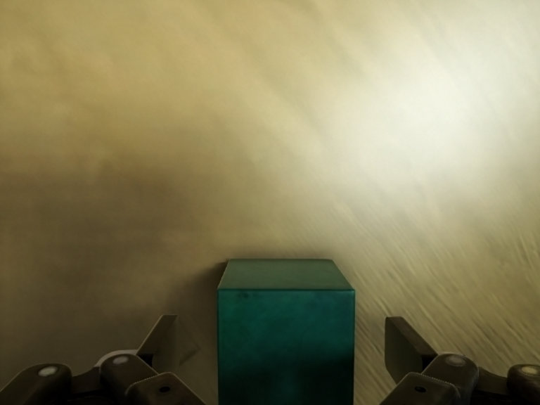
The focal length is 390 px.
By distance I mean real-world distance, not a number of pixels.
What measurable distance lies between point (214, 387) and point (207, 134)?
0.125 m

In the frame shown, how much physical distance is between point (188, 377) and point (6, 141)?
14.4 cm

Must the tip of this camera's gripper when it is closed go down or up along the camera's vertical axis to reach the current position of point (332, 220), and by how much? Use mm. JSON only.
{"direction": "up", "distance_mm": 46}

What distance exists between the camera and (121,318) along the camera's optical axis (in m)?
0.194

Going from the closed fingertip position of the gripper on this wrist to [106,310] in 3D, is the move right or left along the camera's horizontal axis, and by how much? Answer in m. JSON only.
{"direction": "left", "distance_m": 0.086}

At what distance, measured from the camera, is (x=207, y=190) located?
0.619 ft

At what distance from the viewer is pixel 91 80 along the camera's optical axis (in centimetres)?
18.4

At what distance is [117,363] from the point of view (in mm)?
114

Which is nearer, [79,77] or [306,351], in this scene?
[306,351]

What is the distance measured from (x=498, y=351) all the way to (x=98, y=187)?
0.212 meters

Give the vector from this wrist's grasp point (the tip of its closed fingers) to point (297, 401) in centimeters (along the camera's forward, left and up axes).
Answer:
(-3.0, -0.4, -1.8)

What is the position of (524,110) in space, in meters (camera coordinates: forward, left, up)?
(0.185, -0.120, 0.043)

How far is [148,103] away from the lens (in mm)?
185

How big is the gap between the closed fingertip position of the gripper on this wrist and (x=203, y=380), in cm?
5.6

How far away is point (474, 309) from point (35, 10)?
0.826 ft

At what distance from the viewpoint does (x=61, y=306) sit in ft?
0.636

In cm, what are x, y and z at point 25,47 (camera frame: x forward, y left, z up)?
(18.3, 11.3, 7.2)

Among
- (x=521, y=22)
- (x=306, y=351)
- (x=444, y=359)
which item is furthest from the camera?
(x=521, y=22)

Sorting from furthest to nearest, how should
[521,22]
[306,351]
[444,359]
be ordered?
[521,22] → [306,351] → [444,359]

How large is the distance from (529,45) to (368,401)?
18.7cm

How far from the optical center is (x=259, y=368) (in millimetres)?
143

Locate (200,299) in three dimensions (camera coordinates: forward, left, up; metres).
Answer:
(0.193, 0.034, -0.048)

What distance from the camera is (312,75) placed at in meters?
0.184

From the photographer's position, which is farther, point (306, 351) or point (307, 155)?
point (307, 155)

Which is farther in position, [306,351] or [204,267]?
[204,267]

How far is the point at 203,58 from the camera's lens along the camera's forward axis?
18.3 cm

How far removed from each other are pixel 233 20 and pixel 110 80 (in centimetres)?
6.4
